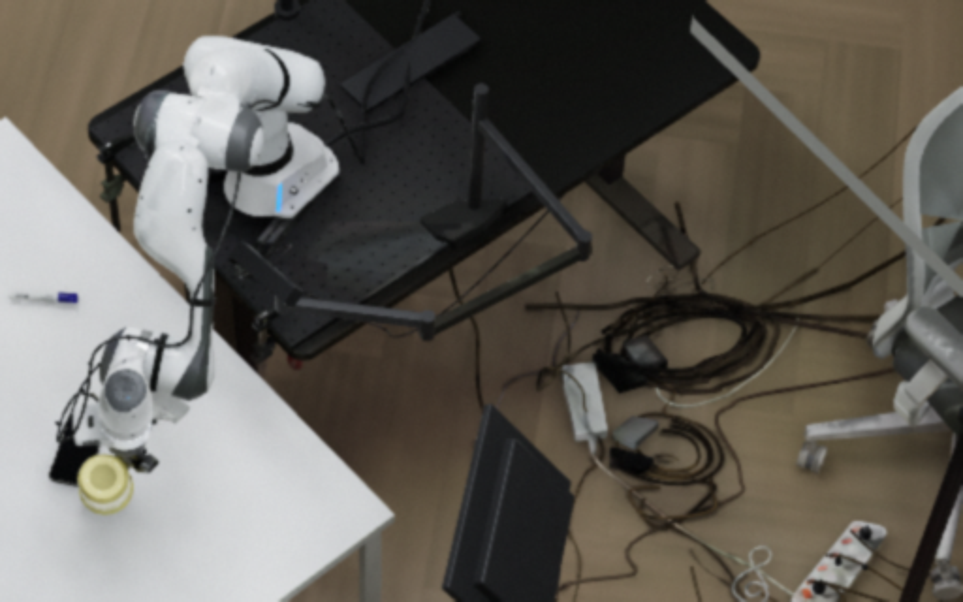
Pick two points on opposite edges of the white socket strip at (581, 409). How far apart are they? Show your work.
Actual span ≈ 8.0 cm
Edges: (568, 412), (603, 405)
Span in the image = √((603 − 568)² + (412 − 405)²) = 36 px
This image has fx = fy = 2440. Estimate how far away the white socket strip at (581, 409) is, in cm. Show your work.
Depth = focal length × actual span / span in the image = 2440 × 8.0 / 36 = 542.2 cm
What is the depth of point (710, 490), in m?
5.248
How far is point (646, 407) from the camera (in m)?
5.363
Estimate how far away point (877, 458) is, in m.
5.307
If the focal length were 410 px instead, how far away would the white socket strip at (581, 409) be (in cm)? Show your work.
Depth = focal length × actual span / span in the image = 410 × 8.0 / 36 = 91.1 cm
